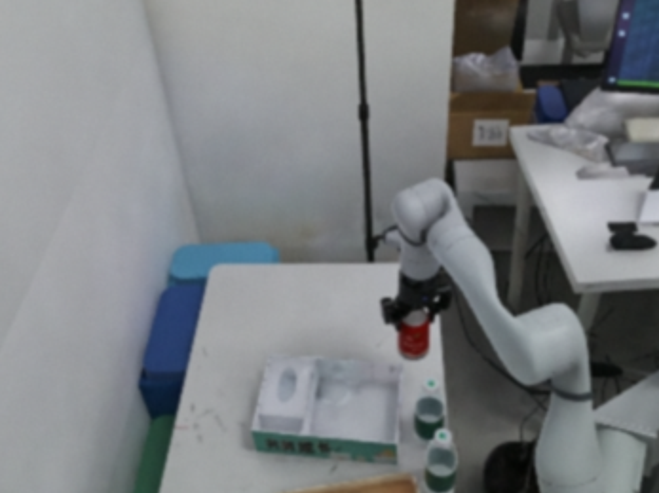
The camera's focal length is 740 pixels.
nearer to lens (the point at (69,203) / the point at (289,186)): the point at (69,203)
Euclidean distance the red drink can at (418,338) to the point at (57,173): 2.6ft
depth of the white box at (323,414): 5.4ft
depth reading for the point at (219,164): 7.4ft
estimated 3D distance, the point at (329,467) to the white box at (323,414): 0.4ft
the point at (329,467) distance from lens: 5.1ft
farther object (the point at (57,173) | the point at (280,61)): the point at (280,61)
